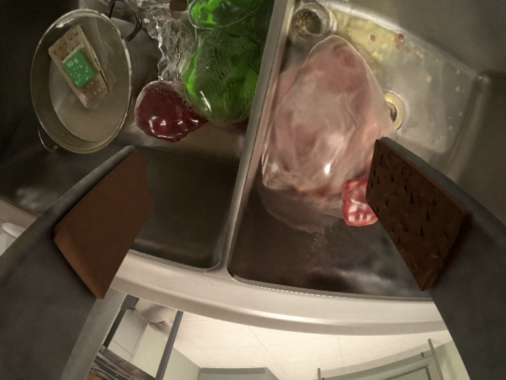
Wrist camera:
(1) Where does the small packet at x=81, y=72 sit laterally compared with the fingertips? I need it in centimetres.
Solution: I'd say 29.0 centimetres to the left.
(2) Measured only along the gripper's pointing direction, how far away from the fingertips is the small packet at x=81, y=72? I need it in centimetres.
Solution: About 27.8 centimetres, forward only.
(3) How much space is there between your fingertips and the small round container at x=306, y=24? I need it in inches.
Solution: Estimated at 15.5 inches.
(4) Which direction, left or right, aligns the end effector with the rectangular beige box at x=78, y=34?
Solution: Left, no doubt.
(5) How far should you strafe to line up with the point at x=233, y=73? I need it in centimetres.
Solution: 3.3 centimetres to the left, more or less.
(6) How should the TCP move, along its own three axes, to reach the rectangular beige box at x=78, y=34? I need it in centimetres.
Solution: It's 28.7 centimetres to the left, 12.7 centimetres up and 27.4 centimetres forward.
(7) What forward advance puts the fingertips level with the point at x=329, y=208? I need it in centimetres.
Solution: I'd say 21.2 centimetres.
